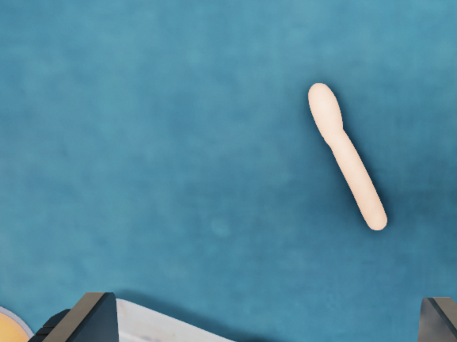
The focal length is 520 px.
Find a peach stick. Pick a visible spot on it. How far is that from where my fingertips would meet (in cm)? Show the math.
Where the fingertips would meet: at (268, 316), depth ≈ 15.3 cm
Peach stick: at (328, 103), depth ≈ 33.9 cm
Ahead = object depth - fingertip depth = 33.9 - 15.3 = 18.6 cm
Right of the fingertips ≈ 4.0 cm
Down from the fingertips ≈ -10.7 cm
Distance = √(ahead² + right² + down²) = √(18.6² + 4.0² + (-10.7)²) = 21.8 cm
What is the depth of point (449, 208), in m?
0.37
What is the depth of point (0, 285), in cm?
39.9
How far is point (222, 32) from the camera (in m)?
0.34
